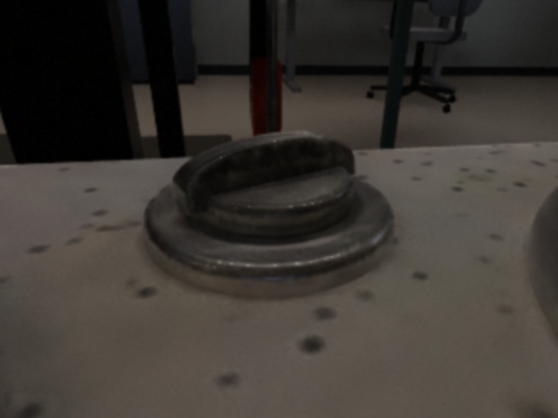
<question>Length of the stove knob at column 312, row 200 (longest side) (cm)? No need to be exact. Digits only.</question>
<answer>4</answer>
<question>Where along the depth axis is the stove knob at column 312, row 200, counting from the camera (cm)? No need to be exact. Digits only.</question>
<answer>8</answer>
